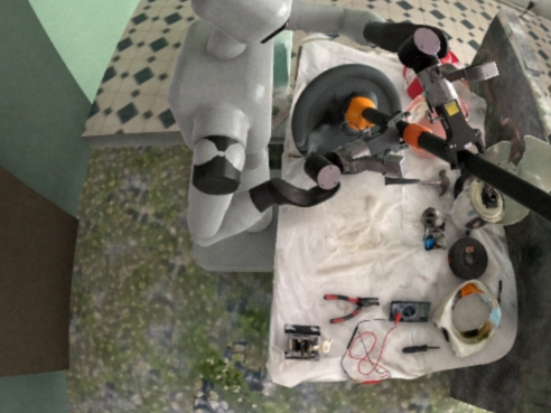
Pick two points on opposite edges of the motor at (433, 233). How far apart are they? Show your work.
Physical size ≈ 14.4 cm
Edges: (433, 207), (433, 249)
Size in pixels = 249 - 207 = 42 px
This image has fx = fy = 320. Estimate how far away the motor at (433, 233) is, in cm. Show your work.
Depth = focal length * physical size / size in pixels = 320 * 14.4 / 42 = 109.7 cm
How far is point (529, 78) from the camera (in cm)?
130.2
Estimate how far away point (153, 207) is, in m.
1.69
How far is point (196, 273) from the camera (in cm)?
159.3
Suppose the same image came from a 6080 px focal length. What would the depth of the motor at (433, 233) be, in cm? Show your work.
Depth = focal length * physical size / size in pixels = 6080 * 14.4 / 42 = 2084.6 cm
